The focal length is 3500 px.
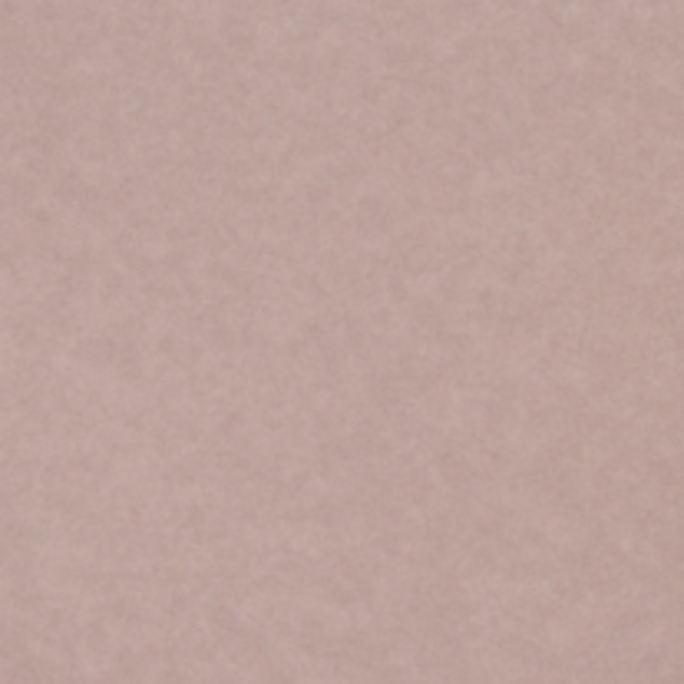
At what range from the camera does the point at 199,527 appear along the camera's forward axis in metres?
1.936

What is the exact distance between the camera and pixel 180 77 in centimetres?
218.8

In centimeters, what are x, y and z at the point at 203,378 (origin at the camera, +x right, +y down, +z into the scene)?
(-8.0, 2.1, 201.3)

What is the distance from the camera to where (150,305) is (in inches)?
80.78

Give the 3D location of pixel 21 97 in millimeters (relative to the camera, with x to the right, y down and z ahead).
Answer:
(-198, -151, 2172)

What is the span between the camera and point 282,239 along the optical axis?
2.092m

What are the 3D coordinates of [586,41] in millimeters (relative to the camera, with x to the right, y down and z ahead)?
(155, -190, 2219)

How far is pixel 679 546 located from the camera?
1933 millimetres

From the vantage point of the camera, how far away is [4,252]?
2.079 m

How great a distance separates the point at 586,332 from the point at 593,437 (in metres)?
0.083

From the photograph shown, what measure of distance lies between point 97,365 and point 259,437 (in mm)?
109

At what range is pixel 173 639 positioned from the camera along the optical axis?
1881mm

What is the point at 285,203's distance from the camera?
2.113 m

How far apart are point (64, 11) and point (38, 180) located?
154 mm

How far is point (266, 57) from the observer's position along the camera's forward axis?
220.2 cm
